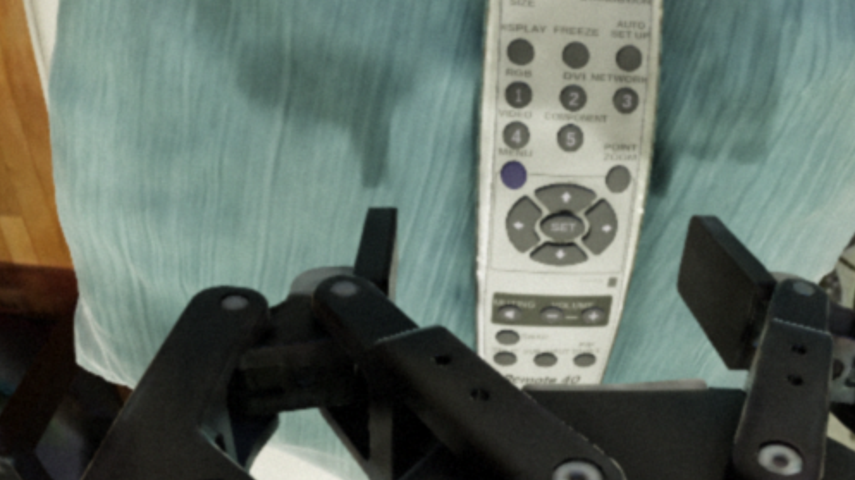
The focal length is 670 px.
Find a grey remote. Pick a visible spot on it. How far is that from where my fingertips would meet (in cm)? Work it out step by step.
Where the fingertips would meet: at (541, 236), depth ≈ 16.8 cm
Grey remote: at (549, 136), depth ≈ 17.0 cm
Forward = object depth - fingertip depth = 17.0 - 16.8 = 0.2 cm
Right of the fingertips ≈ 0.3 cm
Down from the fingertips ≈ -2.5 cm
Straight-line distance = √(forward² + right² + down²) = √(0.2² + 0.3² + (-2.5)²) = 2.5 cm
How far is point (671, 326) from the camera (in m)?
0.203
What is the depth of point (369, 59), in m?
0.176
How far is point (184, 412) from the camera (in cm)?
8.0
